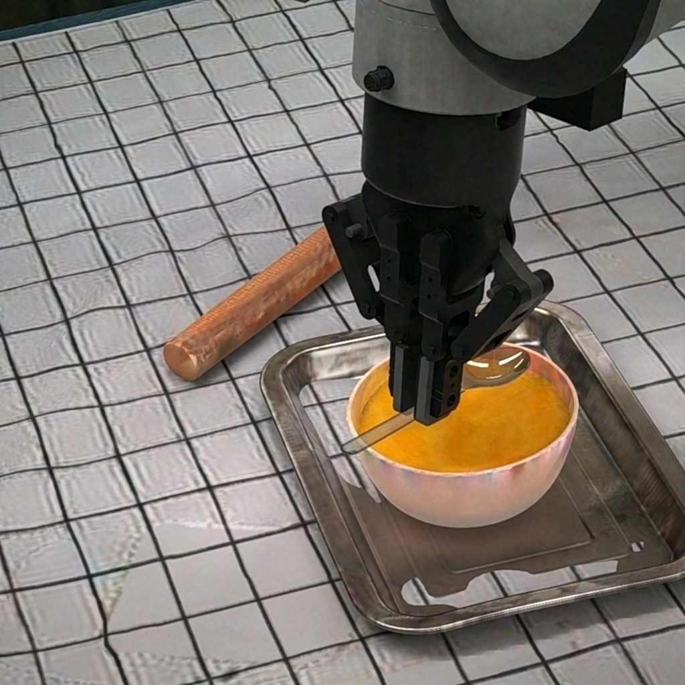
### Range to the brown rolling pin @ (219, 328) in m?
Around 1.34 m

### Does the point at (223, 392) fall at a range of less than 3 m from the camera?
Yes

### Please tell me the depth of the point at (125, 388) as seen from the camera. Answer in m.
Around 1.33 m

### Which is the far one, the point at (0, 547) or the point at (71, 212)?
The point at (71, 212)

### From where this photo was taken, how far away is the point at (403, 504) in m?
Around 1.19 m

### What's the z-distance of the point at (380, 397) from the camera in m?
Around 1.23 m

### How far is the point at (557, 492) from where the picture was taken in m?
Around 1.23 m

